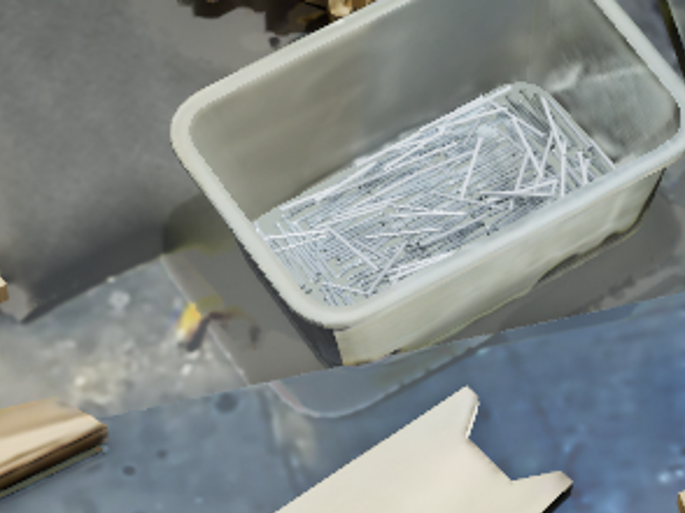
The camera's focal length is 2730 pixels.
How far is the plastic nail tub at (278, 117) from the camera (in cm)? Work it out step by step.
Physical span ≈ 18.4 cm
Edge pixels: (244, 258), (644, 36)
Span in the image = √((644 - 244)² + (258 - 36)²) = 457 px
Distance from the camera = focal length · physical span / span in the image = 2730 · 18.4 / 457 = 109.9 cm
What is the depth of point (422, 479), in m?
1.02
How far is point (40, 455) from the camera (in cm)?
103.0
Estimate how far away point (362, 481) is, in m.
1.02
